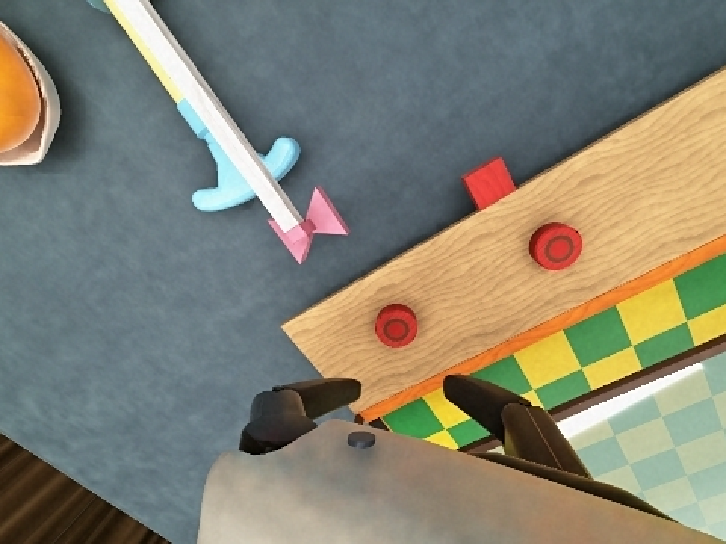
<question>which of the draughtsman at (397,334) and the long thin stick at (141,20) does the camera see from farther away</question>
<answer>Between the draughtsman at (397,334) and the long thin stick at (141,20), the one lying at greater depth is the draughtsman.</answer>
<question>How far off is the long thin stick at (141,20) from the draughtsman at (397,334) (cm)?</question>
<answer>Measured point to point, the draughtsman at (397,334) and the long thin stick at (141,20) are 17.8 cm apart.</answer>
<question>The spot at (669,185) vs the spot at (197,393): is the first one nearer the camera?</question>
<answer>Yes.</answer>
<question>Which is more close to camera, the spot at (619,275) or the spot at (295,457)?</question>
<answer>For the spot at (619,275) versus the spot at (295,457), closer to the camera is the spot at (295,457).</answer>
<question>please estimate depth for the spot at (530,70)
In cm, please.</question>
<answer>Along the camera's viewing axis, the spot at (530,70) is 17.7 cm out.</answer>
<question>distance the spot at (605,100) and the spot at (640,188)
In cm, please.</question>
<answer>As the crow flies, the spot at (605,100) to the spot at (640,188) is 6.4 cm.</answer>
